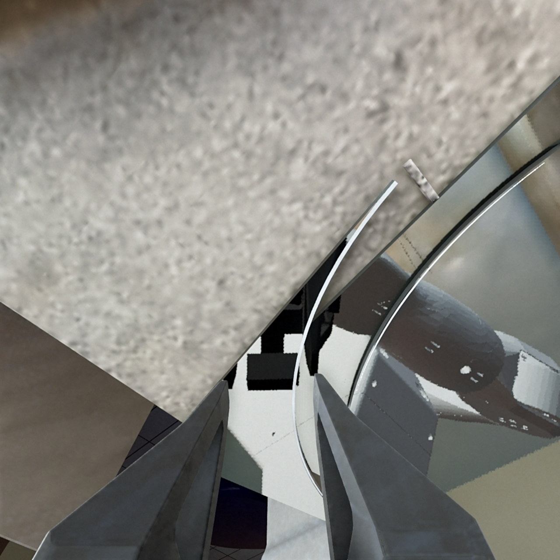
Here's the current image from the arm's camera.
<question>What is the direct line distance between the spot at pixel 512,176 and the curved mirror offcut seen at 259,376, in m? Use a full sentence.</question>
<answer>In the real scene, the spot at pixel 512,176 and the curved mirror offcut seen at 259,376 are separated by 0.115m, point to point.</answer>
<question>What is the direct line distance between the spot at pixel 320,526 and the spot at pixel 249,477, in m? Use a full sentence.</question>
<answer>In the real scene, the spot at pixel 320,526 and the spot at pixel 249,477 are separated by 0.238m, point to point.</answer>
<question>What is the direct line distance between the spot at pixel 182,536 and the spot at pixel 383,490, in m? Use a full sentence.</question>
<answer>In the real scene, the spot at pixel 182,536 and the spot at pixel 383,490 are separated by 0.071m, point to point.</answer>
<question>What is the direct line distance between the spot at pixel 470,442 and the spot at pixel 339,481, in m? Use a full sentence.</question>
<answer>In the real scene, the spot at pixel 470,442 and the spot at pixel 339,481 are separated by 0.087m, point to point.</answer>
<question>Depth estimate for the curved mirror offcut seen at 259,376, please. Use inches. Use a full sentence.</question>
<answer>From the viewpoint of this photo, the curved mirror offcut seen at 259,376 is 5.3in away.</answer>
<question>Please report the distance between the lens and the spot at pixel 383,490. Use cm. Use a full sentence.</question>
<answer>In camera coordinates, the spot at pixel 383,490 has a depth of 6.6cm.</answer>
